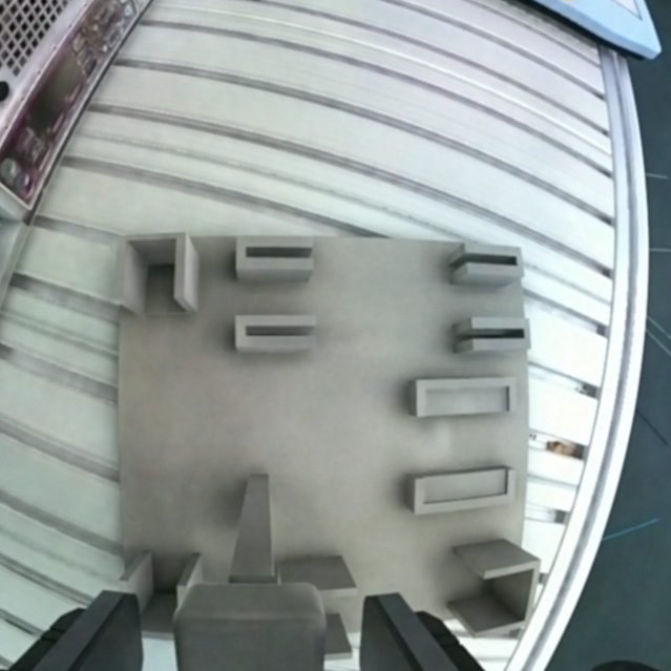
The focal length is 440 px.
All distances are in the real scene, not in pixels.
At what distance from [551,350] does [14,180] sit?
31.2cm

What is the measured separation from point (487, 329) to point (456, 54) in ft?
0.671

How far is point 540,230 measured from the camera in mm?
253

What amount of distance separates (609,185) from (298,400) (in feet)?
0.887

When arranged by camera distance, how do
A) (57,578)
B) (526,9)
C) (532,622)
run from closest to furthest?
1. (57,578)
2. (532,622)
3. (526,9)

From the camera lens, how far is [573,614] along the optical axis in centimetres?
106.5

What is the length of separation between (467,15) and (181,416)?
0.351m

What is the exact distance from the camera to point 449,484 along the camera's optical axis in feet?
0.678

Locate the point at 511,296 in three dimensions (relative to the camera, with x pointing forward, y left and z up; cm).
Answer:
(23.4, -9.9, 2.1)

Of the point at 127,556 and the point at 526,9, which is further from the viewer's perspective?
the point at 526,9

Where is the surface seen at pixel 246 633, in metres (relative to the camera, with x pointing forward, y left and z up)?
(0.064, 0.014, -0.053)

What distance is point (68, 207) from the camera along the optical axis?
20.7 cm

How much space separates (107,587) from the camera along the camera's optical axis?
18.6 centimetres

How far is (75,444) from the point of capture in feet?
0.633

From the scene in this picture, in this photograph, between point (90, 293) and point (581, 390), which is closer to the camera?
point (90, 293)

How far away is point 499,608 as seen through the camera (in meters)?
0.193

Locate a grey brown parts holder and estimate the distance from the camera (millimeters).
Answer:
[364, 447], 211 millimeters

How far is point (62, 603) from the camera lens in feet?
0.586
